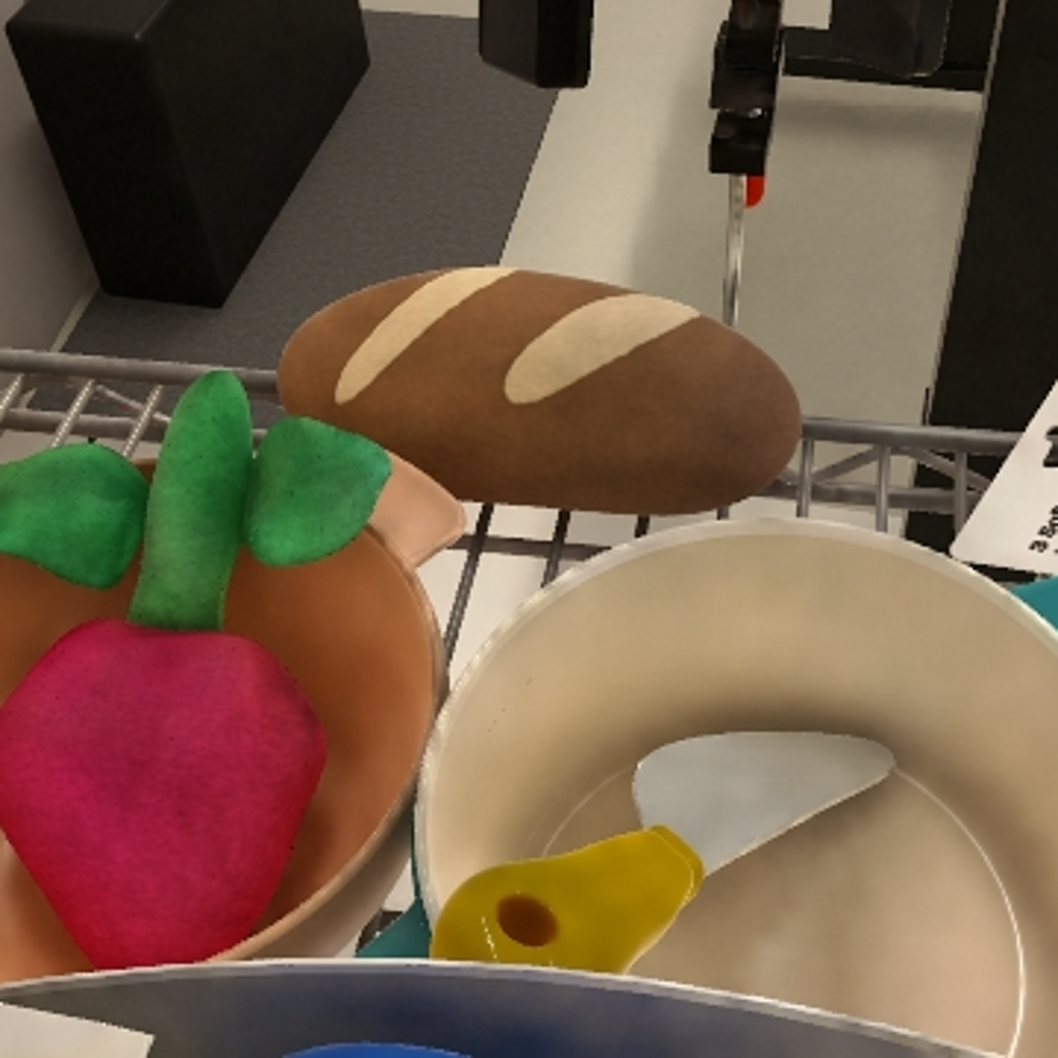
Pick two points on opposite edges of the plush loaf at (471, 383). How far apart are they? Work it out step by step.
Real size ≈ 13.0 cm
Edges: (279, 367), (802, 411)
Size in the image = √((802 - 279)² + (411 - 367)²) = 525 px
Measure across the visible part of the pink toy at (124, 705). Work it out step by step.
Real size ≈ 11.1 cm
Edges: (73, 939), (197, 379)
Size in the image = √((197 - 73)² + (939 - 379)²) = 574 px
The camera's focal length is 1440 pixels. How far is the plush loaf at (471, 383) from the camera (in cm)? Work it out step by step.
Depth = focal length × real size / size in the image = 1440 × 13.0 / 525 = 35.7 cm
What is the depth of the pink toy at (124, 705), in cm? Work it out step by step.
Depth = focal length × real size / size in the image = 1440 × 11.1 / 574 = 27.8 cm
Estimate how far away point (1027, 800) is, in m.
0.29
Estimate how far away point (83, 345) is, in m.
1.51
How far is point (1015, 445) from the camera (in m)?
0.38
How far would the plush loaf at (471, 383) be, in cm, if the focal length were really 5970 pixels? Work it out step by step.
Depth = focal length × real size / size in the image = 5970 × 13.0 / 525 = 147.8 cm
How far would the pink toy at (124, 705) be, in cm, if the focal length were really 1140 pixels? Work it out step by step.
Depth = focal length × real size / size in the image = 1140 × 11.1 / 574 = 22.0 cm
